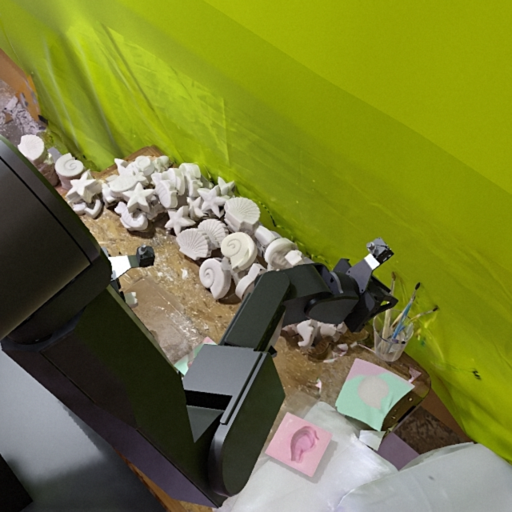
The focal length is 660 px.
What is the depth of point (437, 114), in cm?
81.3
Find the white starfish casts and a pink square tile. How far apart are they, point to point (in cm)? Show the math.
White starfish casts: at (218, 202), depth ≈ 130.4 cm
Pink square tile: at (307, 452), depth ≈ 105.8 cm
Gap in the image plane ≈ 45.2 cm
Depth gap = 130.4 - 105.8 = 24.6 cm
Straight-line distance = sqrt(gap in the image plane^2 + depth gap^2) = sqrt(45.2^2 + 24.6^2) = 51.5 cm
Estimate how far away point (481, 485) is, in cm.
104.6
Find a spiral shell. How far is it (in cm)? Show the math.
Position in the image: (239, 255)
Opposite edges: (226, 258), (253, 241)
Size in pixels = sqrt((253 - 226)^2 + (258 - 241)^2) = 32 px
Physical size ≈ 6.1 cm
Distance from the camera = focal length * physical size / size in pixels = 660 * 6.1 / 32 = 125.8 cm
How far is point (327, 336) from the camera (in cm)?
117.8
